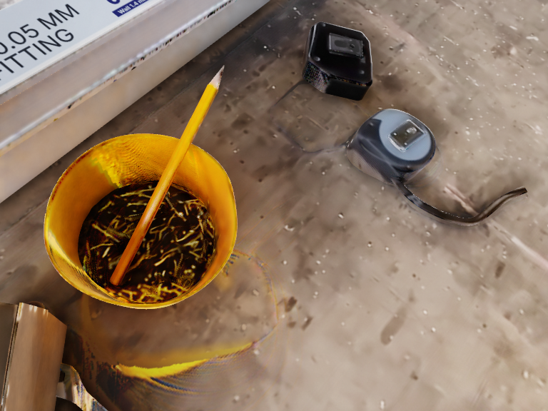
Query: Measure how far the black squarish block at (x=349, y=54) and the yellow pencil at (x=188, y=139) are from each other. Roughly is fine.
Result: I'd say 0.23 m.
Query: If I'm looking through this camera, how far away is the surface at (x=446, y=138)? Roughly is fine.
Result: Maybe 0.46 m.
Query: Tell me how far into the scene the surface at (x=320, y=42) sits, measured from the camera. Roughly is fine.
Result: Approximately 0.44 m.
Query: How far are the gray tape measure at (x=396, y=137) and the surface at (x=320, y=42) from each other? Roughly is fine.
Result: The distance is about 0.13 m.
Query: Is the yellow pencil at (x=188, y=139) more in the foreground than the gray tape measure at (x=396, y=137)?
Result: yes
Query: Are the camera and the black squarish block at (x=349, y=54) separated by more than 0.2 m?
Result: yes
